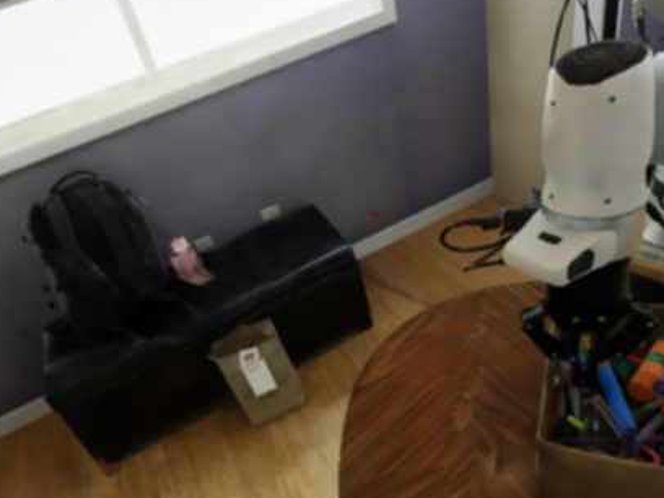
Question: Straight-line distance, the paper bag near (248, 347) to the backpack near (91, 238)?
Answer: I'd say 0.66 m.

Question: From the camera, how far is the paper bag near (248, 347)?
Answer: About 1.85 m.

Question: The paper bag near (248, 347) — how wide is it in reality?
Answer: I'd put it at 0.22 m.

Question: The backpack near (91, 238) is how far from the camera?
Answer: The camera is 1.85 m from the backpack near (91, 238).

